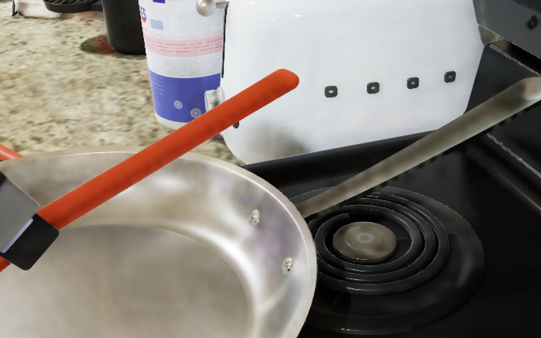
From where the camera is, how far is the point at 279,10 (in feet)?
1.992

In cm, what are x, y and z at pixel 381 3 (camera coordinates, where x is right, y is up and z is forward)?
(10.0, 14.9, 60.5)

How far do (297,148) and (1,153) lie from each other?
1.080 feet

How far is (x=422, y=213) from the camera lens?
1.720 feet

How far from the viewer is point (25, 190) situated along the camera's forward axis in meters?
0.530

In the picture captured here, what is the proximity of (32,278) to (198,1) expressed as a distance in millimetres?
306

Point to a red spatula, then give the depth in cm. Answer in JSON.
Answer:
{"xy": [94, 198], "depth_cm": 31.9}

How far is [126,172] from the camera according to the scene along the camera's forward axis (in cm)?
33.2

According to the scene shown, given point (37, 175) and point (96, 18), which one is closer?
point (37, 175)

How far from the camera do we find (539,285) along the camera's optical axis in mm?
459

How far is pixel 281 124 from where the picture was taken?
2.125ft

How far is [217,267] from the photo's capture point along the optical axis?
47.3 centimetres

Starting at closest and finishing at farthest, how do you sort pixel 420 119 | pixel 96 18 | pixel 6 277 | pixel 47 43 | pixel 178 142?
pixel 178 142
pixel 6 277
pixel 420 119
pixel 47 43
pixel 96 18

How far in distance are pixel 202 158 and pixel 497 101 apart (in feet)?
0.738

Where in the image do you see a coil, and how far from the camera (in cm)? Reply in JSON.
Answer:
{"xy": [365, 278], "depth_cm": 45.8}

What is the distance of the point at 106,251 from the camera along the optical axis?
49.4 cm

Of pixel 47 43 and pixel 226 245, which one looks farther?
pixel 47 43

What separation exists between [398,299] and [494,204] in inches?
5.86

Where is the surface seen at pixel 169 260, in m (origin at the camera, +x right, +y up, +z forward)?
(-0.071, -0.064, 0.482)
